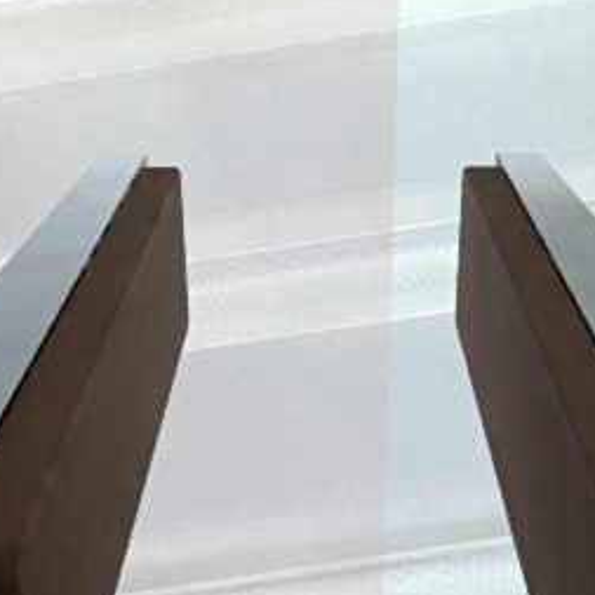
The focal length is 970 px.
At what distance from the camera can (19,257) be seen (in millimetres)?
62

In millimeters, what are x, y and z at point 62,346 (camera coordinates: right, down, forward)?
(-12, 3, 53)

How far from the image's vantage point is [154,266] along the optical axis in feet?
0.223

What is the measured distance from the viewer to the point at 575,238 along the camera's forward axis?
6.3 cm

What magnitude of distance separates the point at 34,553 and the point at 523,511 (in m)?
0.029

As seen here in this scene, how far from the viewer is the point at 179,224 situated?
3.14 inches

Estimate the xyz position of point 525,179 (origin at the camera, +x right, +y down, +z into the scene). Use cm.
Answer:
(1.8, -0.9, 7.4)

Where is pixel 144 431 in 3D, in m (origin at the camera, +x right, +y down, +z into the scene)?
(-0.010, 0.009, 0.066)

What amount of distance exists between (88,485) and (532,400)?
0.95 inches

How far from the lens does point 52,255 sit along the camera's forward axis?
6.2cm

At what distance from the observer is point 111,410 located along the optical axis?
0.055 m

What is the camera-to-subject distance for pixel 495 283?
0.213 feet

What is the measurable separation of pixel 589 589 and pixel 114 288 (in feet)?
0.103

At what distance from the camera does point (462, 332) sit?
0.266ft

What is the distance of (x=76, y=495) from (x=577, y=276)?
0.102 feet

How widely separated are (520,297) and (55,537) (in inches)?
1.14

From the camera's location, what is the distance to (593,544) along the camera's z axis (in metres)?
0.042

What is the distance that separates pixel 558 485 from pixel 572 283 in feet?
0.046
